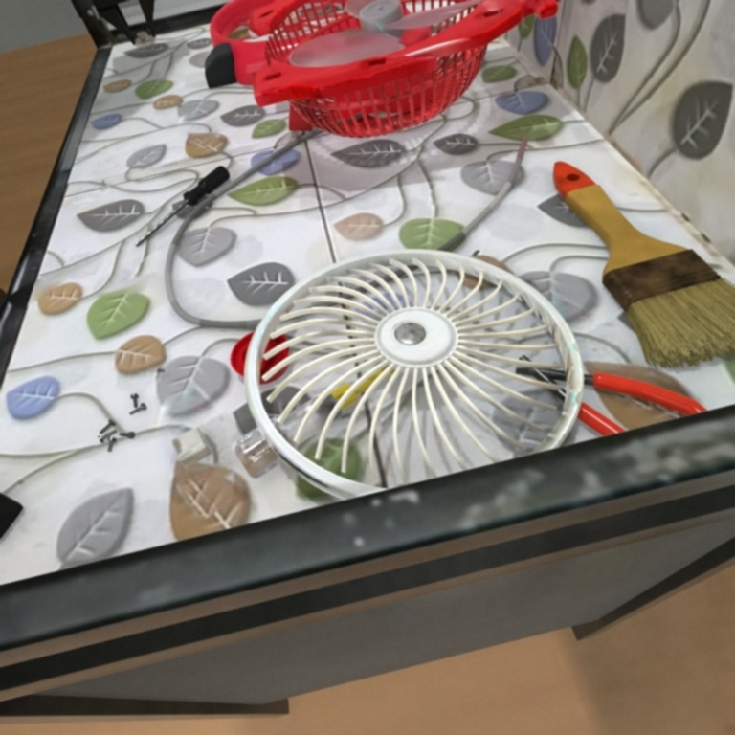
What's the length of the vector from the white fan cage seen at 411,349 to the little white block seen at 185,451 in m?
0.141
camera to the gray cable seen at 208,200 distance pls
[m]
0.428
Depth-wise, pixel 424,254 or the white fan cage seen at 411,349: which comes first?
white fan cage seen at 411,349
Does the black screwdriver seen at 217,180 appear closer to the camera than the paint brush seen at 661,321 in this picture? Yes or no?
no
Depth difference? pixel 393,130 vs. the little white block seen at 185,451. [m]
0.146
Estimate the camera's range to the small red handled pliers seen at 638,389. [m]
0.260
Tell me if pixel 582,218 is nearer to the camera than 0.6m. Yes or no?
yes
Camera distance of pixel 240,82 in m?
0.567
